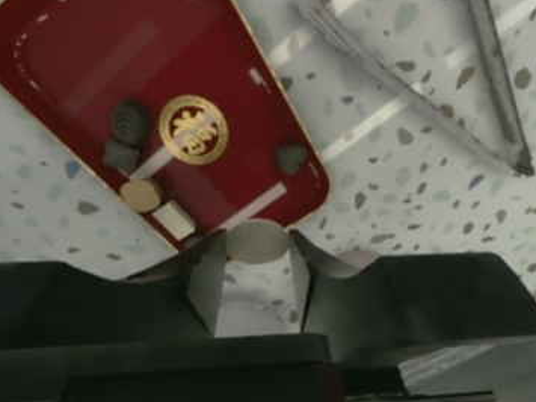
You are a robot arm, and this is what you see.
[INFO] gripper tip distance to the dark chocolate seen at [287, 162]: 9.0 cm.
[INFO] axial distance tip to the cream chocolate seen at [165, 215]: 6.2 cm.
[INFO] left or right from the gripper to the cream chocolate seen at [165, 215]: Left.
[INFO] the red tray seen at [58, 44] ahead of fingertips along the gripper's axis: 12.5 cm.
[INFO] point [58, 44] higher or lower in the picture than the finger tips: Higher.
